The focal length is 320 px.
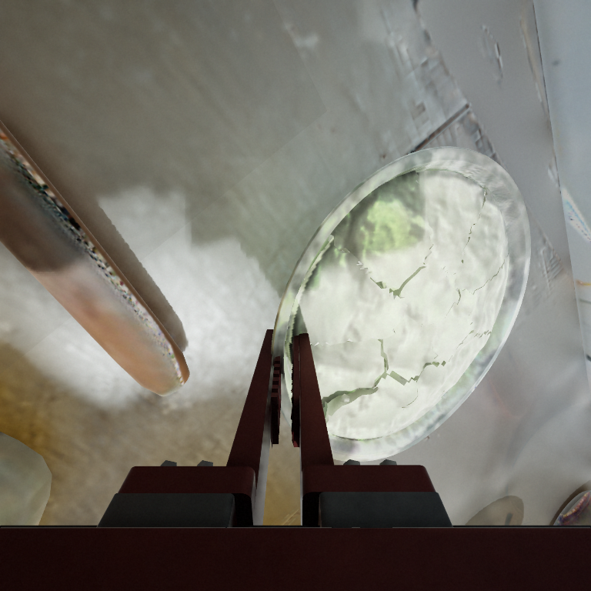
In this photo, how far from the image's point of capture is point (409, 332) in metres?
0.147

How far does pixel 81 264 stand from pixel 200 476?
0.105 meters

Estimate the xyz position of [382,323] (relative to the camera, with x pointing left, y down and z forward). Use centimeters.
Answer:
(-3.7, 1.2, 13.7)

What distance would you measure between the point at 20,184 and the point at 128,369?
8.7cm

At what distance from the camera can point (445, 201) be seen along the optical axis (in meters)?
0.137

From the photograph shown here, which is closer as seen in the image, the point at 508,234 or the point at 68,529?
the point at 68,529

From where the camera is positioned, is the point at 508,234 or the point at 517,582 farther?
the point at 508,234

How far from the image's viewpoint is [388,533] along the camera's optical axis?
0.052 metres

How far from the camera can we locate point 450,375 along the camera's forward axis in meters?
0.178

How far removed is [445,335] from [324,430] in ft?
0.327

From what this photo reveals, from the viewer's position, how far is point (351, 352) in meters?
0.145

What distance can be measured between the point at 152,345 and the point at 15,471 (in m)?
0.072

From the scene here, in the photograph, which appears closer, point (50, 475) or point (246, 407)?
point (246, 407)

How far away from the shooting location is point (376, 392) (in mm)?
153

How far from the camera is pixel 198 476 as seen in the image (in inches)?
2.56

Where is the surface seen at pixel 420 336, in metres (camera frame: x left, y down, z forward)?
(-0.060, 0.020, 0.152)

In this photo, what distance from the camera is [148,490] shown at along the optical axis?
0.204 feet
